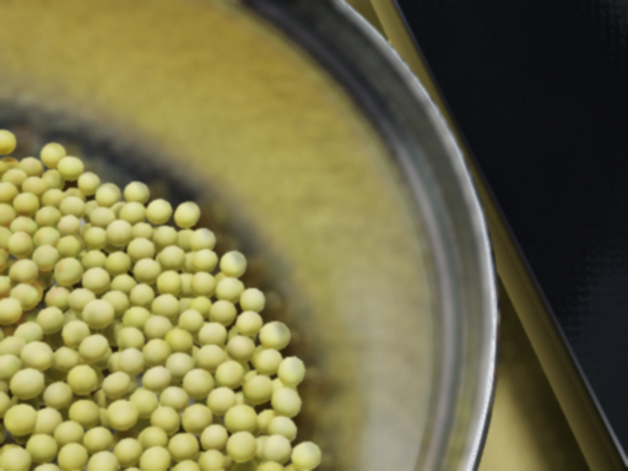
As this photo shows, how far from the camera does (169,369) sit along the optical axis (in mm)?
314

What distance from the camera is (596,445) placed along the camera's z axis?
26.7 centimetres

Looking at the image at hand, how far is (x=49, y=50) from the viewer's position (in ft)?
1.166

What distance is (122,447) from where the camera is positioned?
29.6cm

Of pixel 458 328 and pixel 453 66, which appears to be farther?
pixel 453 66

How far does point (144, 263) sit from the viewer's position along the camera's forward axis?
333 millimetres

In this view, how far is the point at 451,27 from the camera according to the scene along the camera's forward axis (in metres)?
0.346

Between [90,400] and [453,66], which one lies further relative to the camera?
[453,66]

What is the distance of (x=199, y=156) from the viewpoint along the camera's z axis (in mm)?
348

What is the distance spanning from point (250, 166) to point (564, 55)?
8.6 centimetres

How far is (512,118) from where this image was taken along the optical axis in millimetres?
323

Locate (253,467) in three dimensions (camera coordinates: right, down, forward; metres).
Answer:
(-0.014, 0.053, 0.300)

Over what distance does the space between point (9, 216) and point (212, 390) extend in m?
0.078

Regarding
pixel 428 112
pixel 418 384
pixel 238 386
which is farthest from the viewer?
pixel 238 386

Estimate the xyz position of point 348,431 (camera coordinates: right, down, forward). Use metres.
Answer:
(0.008, 0.044, 0.297)

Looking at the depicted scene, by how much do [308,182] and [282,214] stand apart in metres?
0.016

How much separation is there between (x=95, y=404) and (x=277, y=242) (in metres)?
0.062

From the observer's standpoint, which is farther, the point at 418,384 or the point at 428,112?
the point at 428,112

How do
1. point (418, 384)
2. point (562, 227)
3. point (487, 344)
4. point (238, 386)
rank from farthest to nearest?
point (238, 386), point (562, 227), point (418, 384), point (487, 344)

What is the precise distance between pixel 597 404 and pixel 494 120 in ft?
0.280

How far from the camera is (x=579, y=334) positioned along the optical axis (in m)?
0.277

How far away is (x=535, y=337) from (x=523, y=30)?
9.6 centimetres

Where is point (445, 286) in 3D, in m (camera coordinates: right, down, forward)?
(0.026, 0.010, 0.255)
